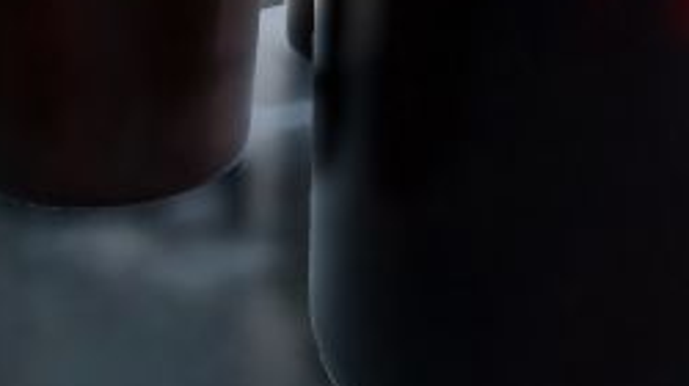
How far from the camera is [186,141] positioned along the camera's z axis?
0.442ft

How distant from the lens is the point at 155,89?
124mm

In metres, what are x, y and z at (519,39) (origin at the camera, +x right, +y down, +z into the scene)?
(0.014, -0.013, 0.052)

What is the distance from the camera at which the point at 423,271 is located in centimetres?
7.0

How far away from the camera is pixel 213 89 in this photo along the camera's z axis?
0.135m

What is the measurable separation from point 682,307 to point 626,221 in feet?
0.036

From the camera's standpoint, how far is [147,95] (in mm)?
124

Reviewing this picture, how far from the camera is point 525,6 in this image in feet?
0.167

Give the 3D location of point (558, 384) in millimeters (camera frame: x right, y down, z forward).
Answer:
(22, 20, 68)

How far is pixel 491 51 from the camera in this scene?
0.054 metres

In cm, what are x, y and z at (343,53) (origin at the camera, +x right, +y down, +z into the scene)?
(0.0, -1.5, 7.0)

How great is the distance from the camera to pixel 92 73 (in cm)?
11.7

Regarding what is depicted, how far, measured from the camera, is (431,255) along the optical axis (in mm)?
68
